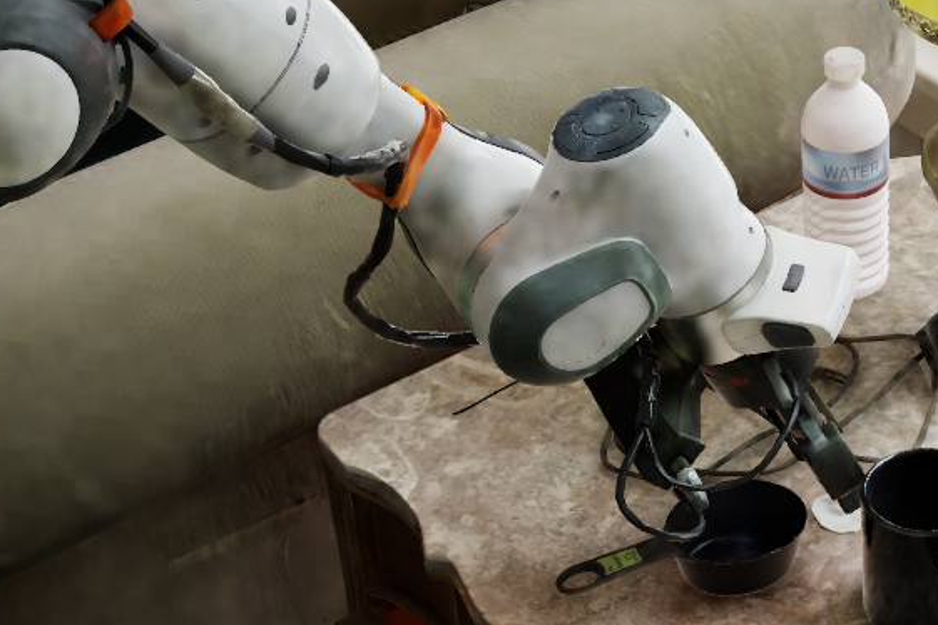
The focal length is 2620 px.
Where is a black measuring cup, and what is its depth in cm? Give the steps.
Position in the image: (764, 553)
Endpoints: (556, 589), (805, 522)
Apparent span = sqrt((805 - 556)**2 + (589 - 522)**2) = 258 px
Physical span ~ 17.4 cm
Depth = focal length * physical span / apparent span = 2620 * 17.4 / 258 = 176.7 cm
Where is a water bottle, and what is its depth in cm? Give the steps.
Position in the image: (841, 216)
Endpoints: (802, 188), (887, 188)
Apparent span = 887 - 802 = 85 px
Physical span ~ 6.2 cm
Depth = focal length * physical span / apparent span = 2620 * 6.2 / 85 = 191.1 cm
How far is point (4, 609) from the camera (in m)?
1.97
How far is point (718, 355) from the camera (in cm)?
159.0
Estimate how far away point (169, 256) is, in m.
1.80
